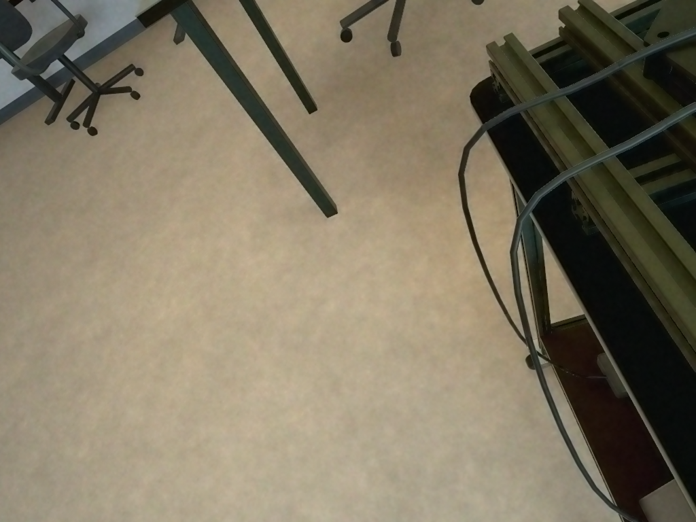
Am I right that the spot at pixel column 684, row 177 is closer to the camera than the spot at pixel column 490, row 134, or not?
Yes
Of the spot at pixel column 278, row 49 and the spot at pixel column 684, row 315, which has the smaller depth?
The spot at pixel column 684, row 315
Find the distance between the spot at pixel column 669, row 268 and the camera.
Around 176mm
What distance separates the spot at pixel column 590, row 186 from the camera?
Around 205mm
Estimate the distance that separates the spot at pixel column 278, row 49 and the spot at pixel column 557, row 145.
Around 1470mm
